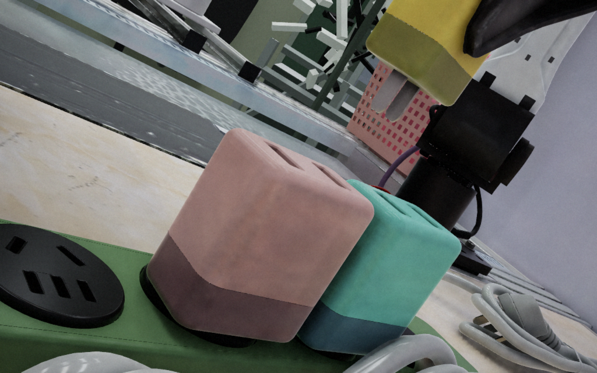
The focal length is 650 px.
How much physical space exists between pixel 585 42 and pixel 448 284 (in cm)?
56.2

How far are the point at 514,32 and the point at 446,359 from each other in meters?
0.114

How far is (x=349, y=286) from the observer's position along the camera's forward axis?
0.180m

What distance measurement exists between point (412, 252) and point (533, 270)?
0.744 metres

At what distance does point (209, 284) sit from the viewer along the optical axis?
151 mm

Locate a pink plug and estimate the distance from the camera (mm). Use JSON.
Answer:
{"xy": [235, 266], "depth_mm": 151}

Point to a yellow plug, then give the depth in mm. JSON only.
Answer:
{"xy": [401, 30], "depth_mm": 218}

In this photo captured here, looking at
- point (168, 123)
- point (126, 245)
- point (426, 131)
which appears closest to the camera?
point (126, 245)

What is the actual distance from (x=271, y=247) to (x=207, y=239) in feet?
0.050

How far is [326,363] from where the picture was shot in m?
0.190

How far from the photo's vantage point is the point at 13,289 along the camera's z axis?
133 millimetres

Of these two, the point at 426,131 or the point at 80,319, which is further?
the point at 426,131

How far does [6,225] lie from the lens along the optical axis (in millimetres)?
154

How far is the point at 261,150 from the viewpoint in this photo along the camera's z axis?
0.152 m

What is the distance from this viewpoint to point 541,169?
0.909m

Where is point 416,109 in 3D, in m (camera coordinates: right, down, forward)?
(0.198, -0.129, 1.094)

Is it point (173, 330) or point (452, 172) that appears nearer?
point (173, 330)

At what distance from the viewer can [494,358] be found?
0.412 metres

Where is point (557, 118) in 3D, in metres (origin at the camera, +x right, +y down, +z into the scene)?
(0.363, -0.095, 0.916)
